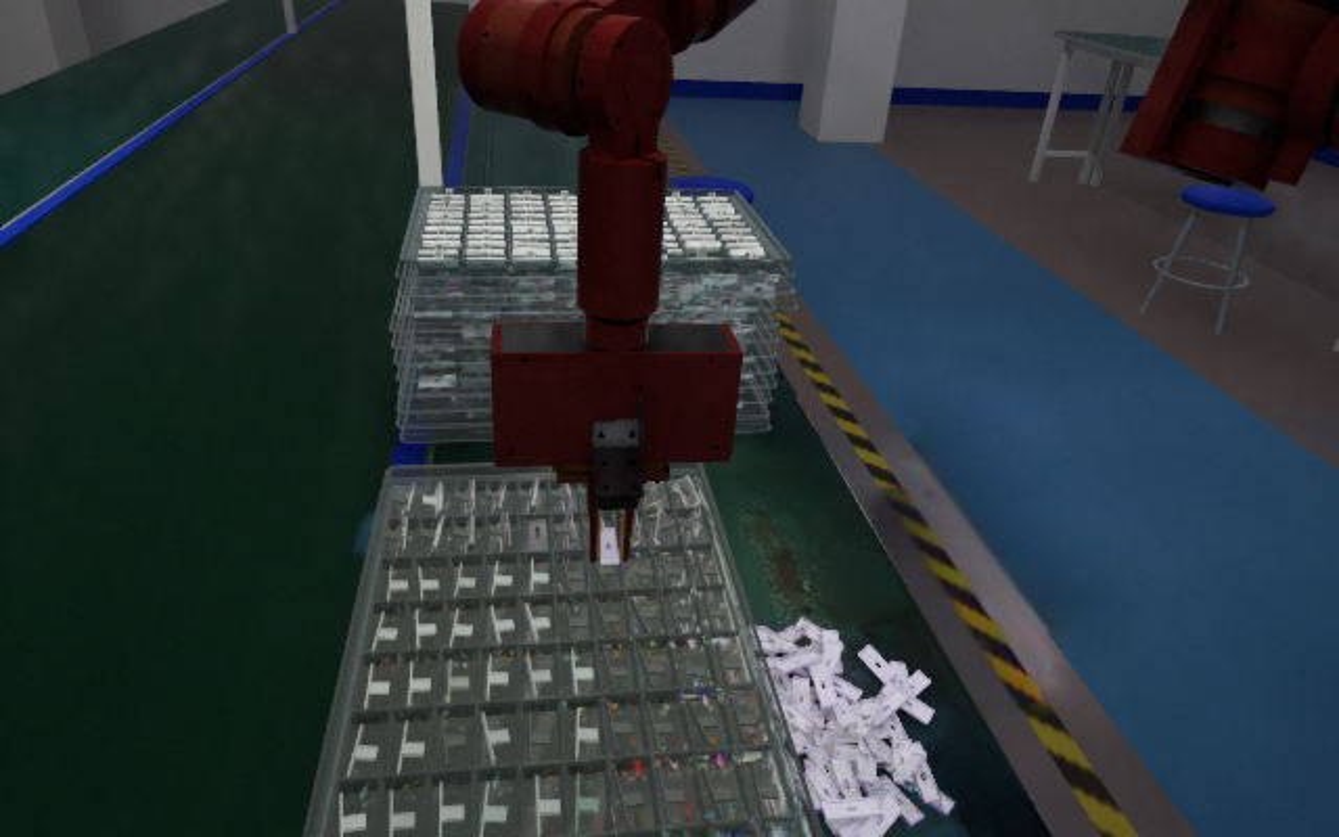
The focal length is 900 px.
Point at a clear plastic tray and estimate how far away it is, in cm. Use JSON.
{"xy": [599, 771], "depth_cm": 46.9}
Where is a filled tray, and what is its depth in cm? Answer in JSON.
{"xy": [432, 252], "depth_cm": 85.0}
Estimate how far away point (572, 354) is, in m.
0.495
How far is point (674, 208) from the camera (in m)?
1.013
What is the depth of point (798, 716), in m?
0.604
